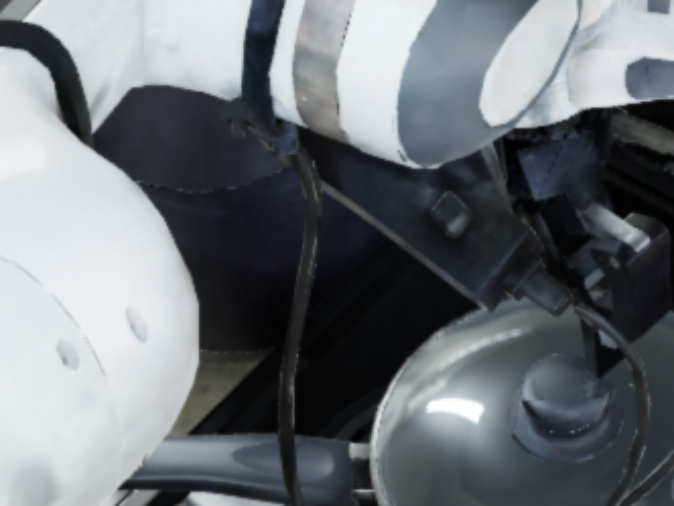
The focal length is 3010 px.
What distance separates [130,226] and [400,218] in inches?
10.83

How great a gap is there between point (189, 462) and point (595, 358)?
9.52 inches

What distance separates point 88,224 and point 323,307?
730 millimetres

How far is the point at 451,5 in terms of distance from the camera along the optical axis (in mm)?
1086

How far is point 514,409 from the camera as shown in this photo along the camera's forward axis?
1.465 m

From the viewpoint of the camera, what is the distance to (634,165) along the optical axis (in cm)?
154.1

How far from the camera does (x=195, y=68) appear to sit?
1.139 meters

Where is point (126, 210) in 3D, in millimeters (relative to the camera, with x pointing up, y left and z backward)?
(14, 67, -955)

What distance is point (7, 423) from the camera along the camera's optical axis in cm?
89.1

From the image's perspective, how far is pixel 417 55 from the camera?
1.085 m

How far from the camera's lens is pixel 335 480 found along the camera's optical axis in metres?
1.490

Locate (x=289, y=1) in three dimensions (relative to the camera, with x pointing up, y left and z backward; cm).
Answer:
(9.2, 1.7, -110.3)

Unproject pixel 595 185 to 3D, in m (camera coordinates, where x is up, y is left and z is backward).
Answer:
(0.029, -0.110, -1.284)

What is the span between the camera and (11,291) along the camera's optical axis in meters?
0.911

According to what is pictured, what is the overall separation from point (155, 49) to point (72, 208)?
7.99 inches

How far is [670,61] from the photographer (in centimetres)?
121.1

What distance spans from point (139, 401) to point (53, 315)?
0.143 ft
